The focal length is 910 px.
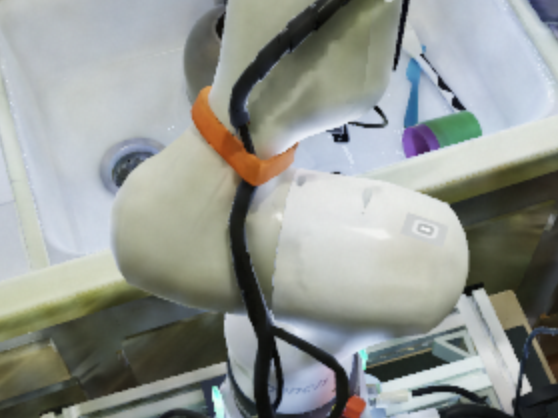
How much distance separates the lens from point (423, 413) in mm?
879

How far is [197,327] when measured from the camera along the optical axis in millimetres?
1261

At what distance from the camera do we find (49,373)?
1206 mm

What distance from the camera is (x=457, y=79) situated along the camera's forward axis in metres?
1.477

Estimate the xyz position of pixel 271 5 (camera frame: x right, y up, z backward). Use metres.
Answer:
(-0.004, 0.118, -0.548)

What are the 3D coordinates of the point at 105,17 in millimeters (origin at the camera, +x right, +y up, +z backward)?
(-268, 294, -1455)

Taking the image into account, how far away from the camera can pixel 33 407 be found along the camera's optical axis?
126.6 centimetres

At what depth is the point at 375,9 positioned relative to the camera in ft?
1.811

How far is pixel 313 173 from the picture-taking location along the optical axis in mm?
635

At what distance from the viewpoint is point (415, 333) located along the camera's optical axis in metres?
0.624

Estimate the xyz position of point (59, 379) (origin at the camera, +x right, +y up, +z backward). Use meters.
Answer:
(-0.298, -0.231, -1.230)

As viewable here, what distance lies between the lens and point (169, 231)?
0.610 metres
